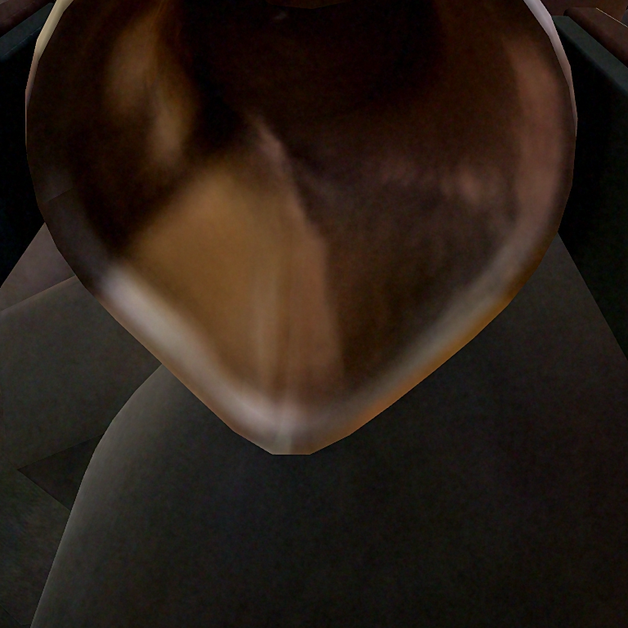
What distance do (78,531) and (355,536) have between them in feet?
0.32

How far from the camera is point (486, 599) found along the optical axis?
10.4 cm

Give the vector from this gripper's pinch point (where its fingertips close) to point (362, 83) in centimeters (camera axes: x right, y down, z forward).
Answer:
(0.8, -0.2, 1.2)

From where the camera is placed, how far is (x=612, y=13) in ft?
0.46

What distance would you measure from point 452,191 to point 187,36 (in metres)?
0.05

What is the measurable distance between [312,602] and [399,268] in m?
0.06

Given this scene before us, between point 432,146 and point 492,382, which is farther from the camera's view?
point 492,382

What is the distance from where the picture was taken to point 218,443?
157 mm

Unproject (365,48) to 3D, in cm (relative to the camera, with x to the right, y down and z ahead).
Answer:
(0.8, -4.1, 11.5)

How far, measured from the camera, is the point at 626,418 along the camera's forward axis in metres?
0.12

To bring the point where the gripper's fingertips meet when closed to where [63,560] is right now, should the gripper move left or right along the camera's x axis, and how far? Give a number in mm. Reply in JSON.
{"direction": "left", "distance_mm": 64}

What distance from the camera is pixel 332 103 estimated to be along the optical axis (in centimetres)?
11.9

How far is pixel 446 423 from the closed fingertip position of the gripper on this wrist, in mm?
63

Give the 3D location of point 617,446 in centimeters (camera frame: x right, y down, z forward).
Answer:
(4.7, 2.1, 11.6)

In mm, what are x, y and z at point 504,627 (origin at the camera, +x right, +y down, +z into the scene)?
(26, 42, 101)

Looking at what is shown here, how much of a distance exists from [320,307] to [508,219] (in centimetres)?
3.3

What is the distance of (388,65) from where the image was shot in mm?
115

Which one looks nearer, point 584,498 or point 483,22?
point 483,22

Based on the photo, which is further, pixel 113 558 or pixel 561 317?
pixel 113 558

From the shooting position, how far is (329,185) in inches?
4.41

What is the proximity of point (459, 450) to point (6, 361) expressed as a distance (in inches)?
9.56

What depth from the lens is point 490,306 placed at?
0.08 meters

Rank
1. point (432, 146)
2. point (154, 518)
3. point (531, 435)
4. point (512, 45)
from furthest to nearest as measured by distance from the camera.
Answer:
point (154, 518) > point (531, 435) > point (432, 146) > point (512, 45)

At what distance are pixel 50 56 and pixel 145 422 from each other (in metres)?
0.14

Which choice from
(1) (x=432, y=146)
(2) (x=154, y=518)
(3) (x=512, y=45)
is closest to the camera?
(3) (x=512, y=45)

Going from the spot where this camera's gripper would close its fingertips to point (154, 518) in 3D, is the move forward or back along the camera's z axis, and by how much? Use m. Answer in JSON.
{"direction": "forward", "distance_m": 0.051}

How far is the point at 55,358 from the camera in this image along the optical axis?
0.30 m
